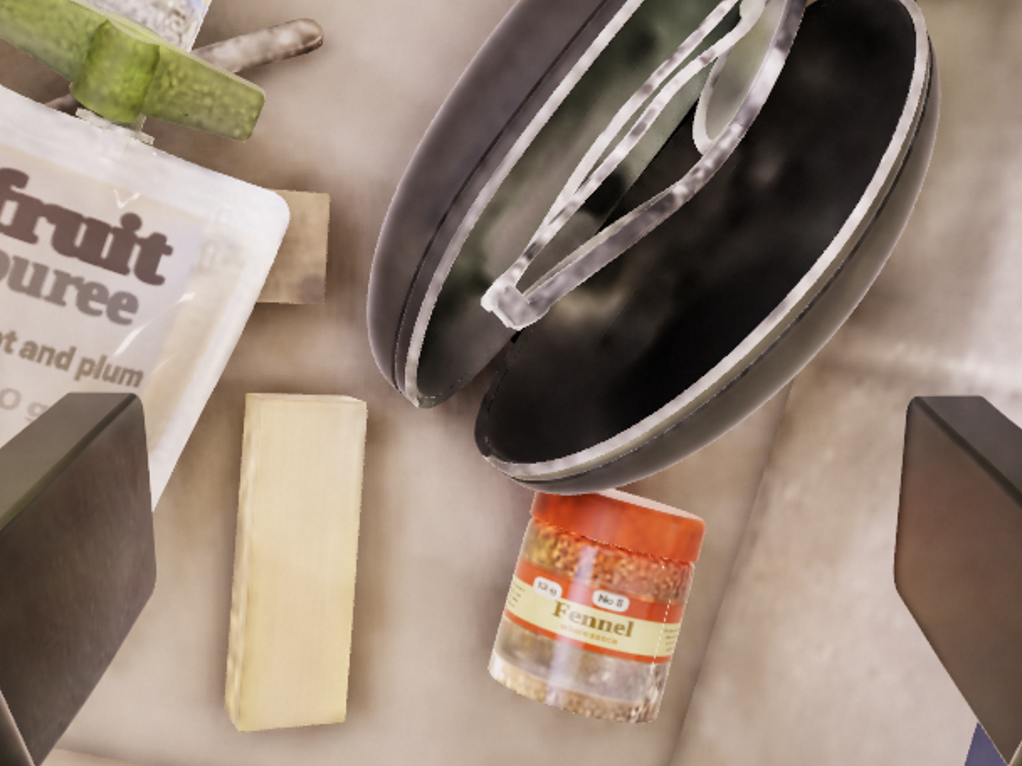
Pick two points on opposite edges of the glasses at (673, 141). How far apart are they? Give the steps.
True size ≈ 2.7 cm
Opposite edges: (627, 100), (712, 176)
Apparent size = √((712 − 627)² + (176 − 100)²) = 114 px
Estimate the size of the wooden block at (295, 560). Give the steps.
True size ≈ 7.6 cm
Opposite edges: (283, 727), (307, 394)
Apparent size = √((307 − 283)² + (727 − 394)²) = 334 px
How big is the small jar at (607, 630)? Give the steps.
True size ≈ 4.2 cm
Opposite edges: (506, 602), (673, 648)
Apparent size = √((673 − 506)² + (648 − 602)²) = 173 px
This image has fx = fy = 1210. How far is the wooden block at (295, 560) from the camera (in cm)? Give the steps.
Depth = focal length × true size / apparent size = 1210 × 7.6 / 334 = 27.5 cm
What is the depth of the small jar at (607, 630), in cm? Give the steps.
Depth = focal length × true size / apparent size = 1210 × 4.2 / 173 = 29.4 cm
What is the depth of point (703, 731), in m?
0.340
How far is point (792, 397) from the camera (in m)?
0.357
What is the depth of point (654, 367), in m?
0.314
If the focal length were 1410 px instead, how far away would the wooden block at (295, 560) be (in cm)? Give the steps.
Depth = focal length × true size / apparent size = 1410 × 7.6 / 334 = 32.1 cm
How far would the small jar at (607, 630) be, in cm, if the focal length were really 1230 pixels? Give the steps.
Depth = focal length × true size / apparent size = 1230 × 4.2 / 173 = 29.9 cm
